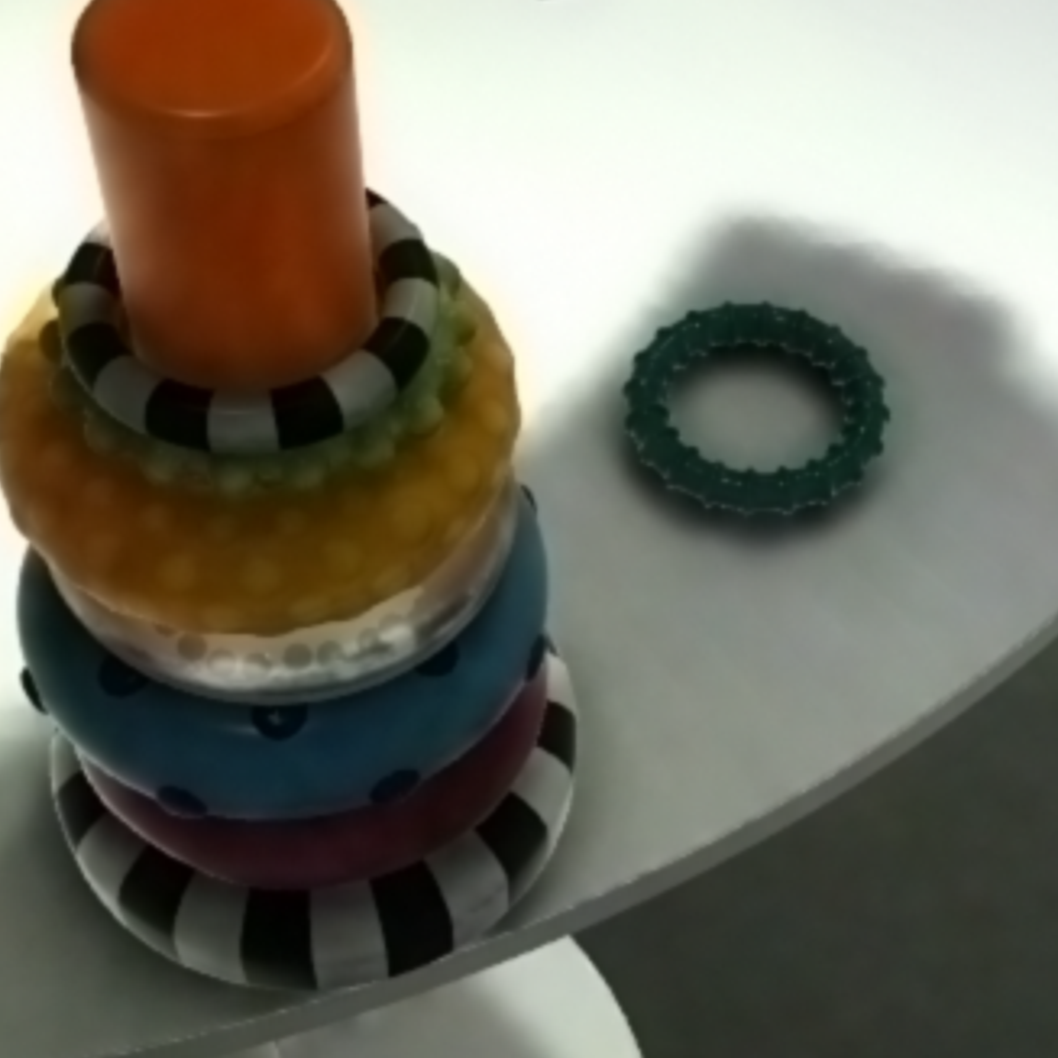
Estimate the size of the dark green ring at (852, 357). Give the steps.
True size ≈ 6.0 cm
Opposite edges: (628, 407), (886, 407)
Size in the image = 886 - 628 = 258 px
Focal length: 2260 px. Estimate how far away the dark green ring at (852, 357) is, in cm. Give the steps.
Distance from the camera = focal length · true size / size in the image = 2260 · 6.0 / 258 = 52.6 cm
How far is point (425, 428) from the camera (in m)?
0.36
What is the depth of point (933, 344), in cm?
55.6
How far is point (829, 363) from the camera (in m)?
0.54
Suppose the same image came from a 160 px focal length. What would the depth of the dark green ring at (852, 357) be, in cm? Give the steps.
Distance from the camera = focal length · true size / size in the image = 160 · 6.0 / 258 = 3.7 cm
